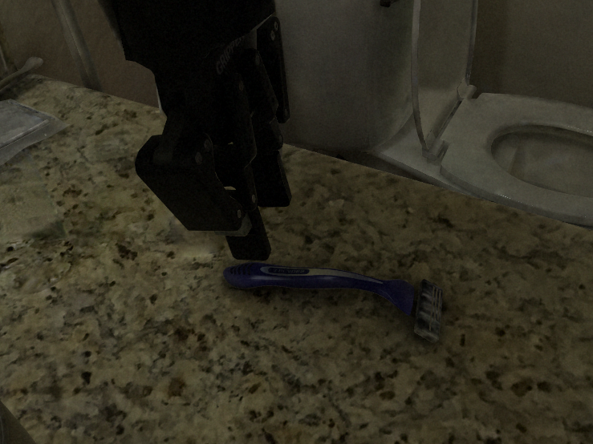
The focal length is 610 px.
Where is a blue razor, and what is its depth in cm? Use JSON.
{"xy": [270, 277], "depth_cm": 36.1}
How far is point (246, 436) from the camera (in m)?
0.302
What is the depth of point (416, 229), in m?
0.400
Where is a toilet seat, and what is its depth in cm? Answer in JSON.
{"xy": [483, 121], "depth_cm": 117.3}
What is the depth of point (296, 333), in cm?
34.6
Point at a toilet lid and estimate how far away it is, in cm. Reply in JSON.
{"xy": [437, 23], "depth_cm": 103.8}
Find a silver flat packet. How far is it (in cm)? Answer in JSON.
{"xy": [14, 126], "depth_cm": 51.8}
